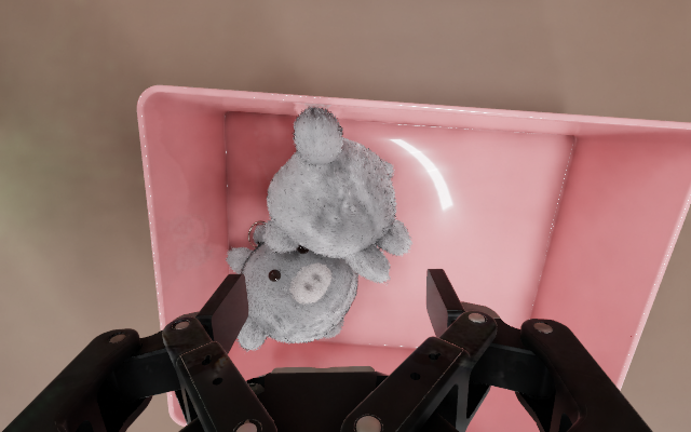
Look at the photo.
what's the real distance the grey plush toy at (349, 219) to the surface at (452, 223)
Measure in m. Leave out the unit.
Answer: 0.125
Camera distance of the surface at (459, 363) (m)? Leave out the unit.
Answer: 0.085
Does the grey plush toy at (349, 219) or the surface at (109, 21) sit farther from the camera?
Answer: surface at (109, 21)
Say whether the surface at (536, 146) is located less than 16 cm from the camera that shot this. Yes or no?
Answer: no
